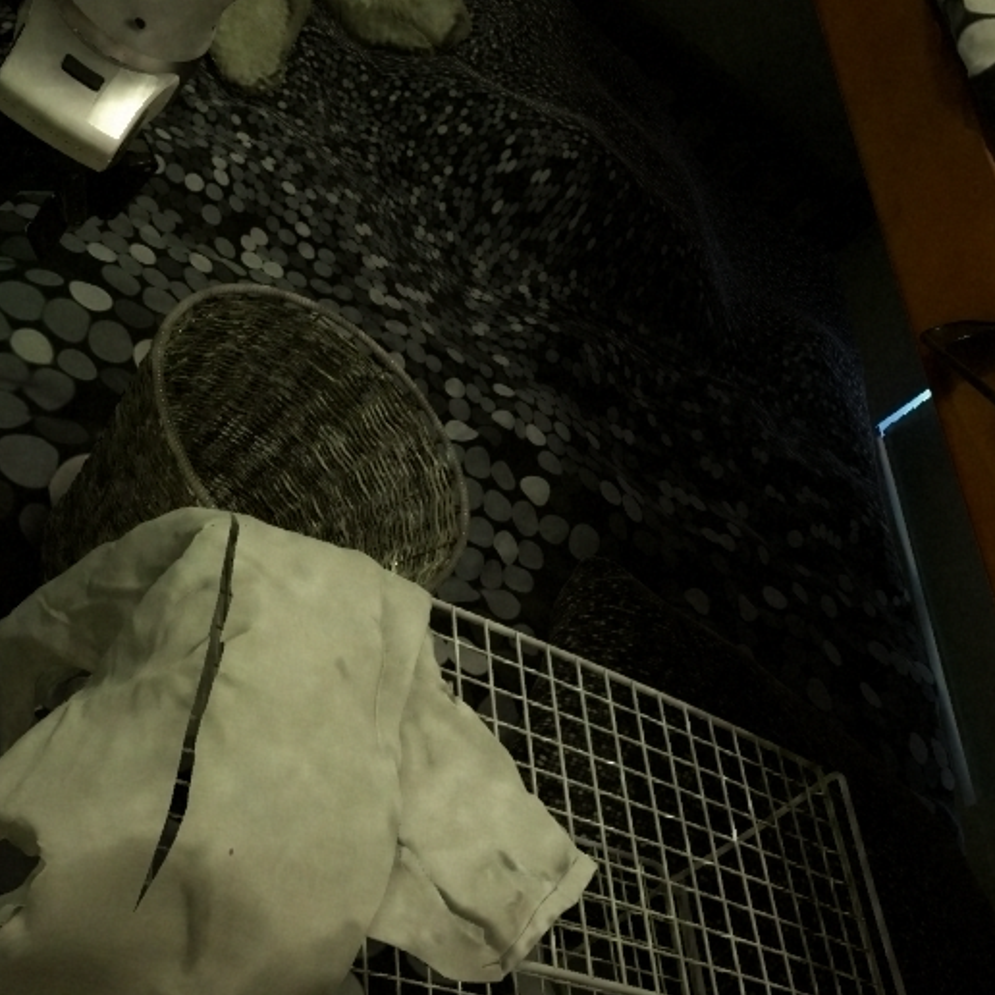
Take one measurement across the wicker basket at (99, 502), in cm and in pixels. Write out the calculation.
True size ≈ 27.5 cm
Edge pixels: (102, 435), (451, 440)
Size in the image = sqrt((451 - 102)^2 + (440 - 435)^2) = 349 px
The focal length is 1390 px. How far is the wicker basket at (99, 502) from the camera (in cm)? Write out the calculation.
Depth = focal length * true size / size in the image = 1390 * 27.5 / 349 = 109.5 cm
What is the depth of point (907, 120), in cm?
102.1
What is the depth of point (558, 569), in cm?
163.1
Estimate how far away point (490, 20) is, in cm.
202.9
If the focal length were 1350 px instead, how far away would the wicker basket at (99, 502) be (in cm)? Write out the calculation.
Depth = focal length * true size / size in the image = 1350 * 27.5 / 349 = 106.4 cm
